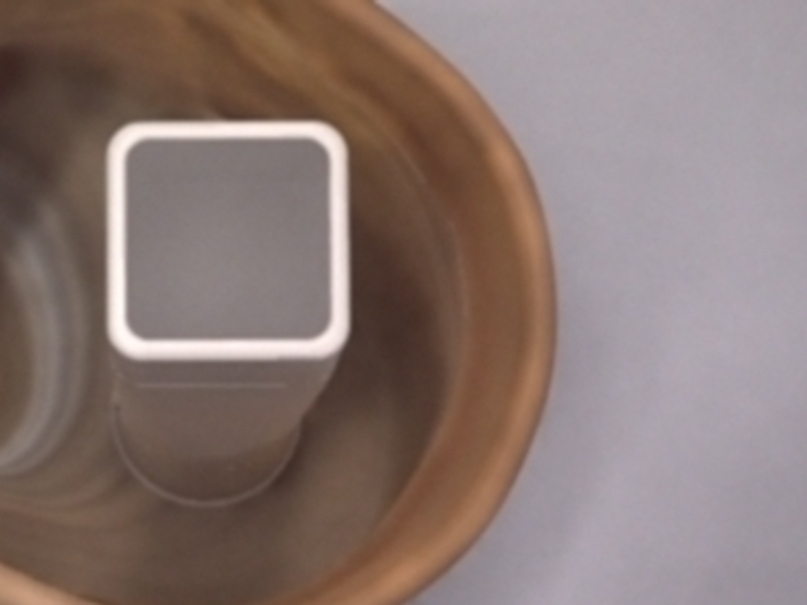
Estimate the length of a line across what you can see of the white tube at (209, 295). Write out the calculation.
True size ≈ 2.0 cm
Opposite edges: (107, 295), (349, 295)
Apparent size = 349 - 107 = 242 px
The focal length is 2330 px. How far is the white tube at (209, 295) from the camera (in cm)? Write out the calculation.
Depth = focal length * true size / apparent size = 2330 * 2.0 / 242 = 19.3 cm
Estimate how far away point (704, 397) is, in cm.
28.2
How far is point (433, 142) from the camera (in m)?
0.220
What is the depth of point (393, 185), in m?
0.241
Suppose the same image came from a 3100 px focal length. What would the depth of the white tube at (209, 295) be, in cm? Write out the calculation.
Depth = focal length * true size / apparent size = 3100 * 2.0 / 242 = 25.6 cm
